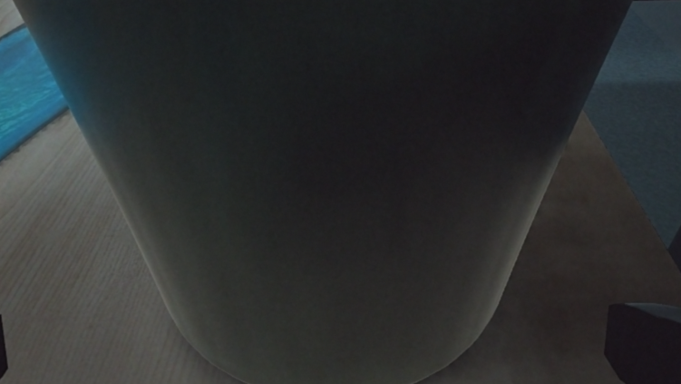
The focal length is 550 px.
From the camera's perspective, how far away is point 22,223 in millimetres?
293

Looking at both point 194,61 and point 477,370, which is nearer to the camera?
point 194,61

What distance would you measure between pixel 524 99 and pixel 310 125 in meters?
0.05

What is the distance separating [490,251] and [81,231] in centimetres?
21.4

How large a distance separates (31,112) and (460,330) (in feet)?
1.04

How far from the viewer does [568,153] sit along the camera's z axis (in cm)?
33.7

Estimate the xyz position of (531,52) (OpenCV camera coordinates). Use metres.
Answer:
(0.041, -0.030, 0.118)

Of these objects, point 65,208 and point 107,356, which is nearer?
point 107,356

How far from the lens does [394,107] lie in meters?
0.12

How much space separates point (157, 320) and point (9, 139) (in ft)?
0.61

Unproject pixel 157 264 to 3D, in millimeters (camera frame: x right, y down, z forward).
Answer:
(-64, 25, 193)

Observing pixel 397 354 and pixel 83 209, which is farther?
pixel 83 209

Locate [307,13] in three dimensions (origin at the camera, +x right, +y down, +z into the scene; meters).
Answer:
(-0.006, -0.032, 0.099)

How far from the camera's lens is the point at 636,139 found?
137.3cm

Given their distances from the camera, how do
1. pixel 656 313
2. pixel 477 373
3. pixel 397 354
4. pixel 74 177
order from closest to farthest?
pixel 656 313, pixel 397 354, pixel 477 373, pixel 74 177

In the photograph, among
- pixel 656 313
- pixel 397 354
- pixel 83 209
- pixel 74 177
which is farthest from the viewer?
pixel 74 177

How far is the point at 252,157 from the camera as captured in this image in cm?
12.6

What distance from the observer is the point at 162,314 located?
0.816ft

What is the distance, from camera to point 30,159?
335 mm

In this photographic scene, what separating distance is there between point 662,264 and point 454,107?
207 millimetres

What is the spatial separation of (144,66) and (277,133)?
0.03 metres

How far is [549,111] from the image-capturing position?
0.458 ft

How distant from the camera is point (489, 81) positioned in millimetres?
118
